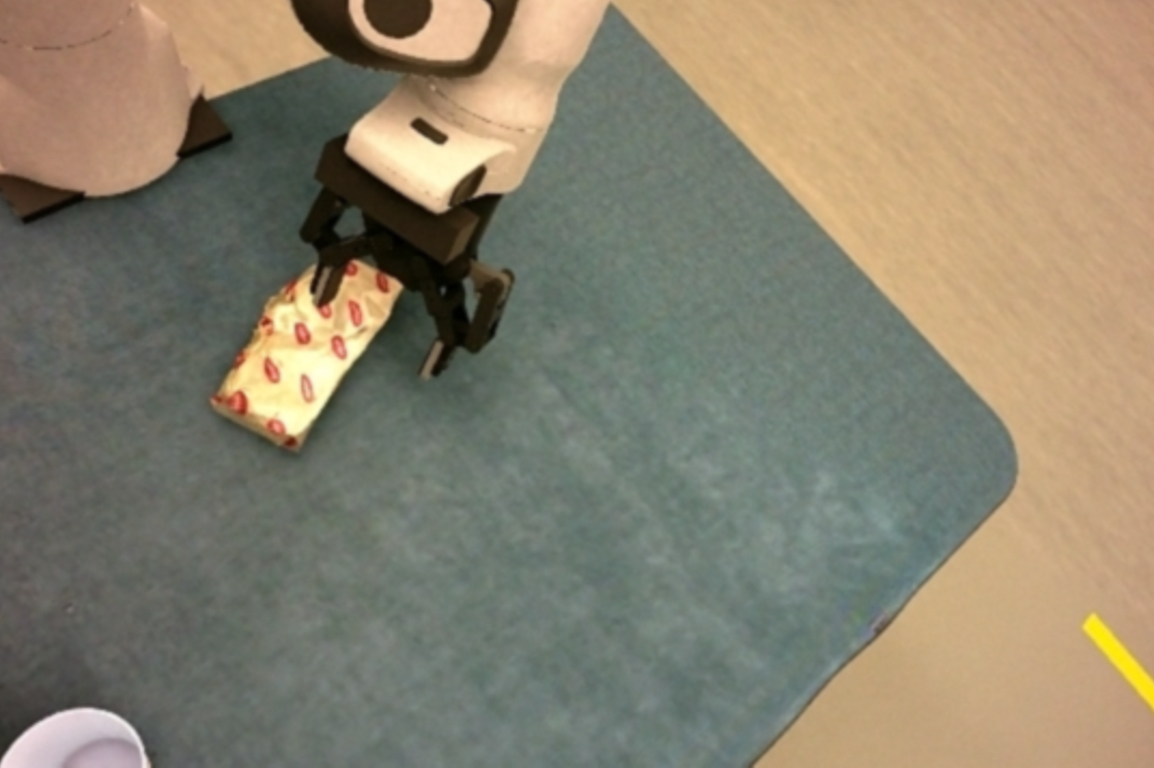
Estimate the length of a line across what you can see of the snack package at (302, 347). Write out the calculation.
Physical span: about 15.4 cm
Edge pixels: (248, 427), (360, 262)
Apparent span = sqrt((360 - 248)^2 + (427 - 262)^2) = 199 px
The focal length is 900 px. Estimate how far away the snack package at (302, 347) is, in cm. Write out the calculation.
Depth = focal length * physical span / apparent span = 900 * 15.4 / 199 = 69.6 cm
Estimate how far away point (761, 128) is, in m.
1.986
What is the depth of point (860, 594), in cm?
74.3
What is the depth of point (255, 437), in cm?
66.4
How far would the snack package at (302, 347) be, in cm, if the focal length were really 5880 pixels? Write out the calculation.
Depth = focal length * physical span / apparent span = 5880 * 15.4 / 199 = 455.0 cm
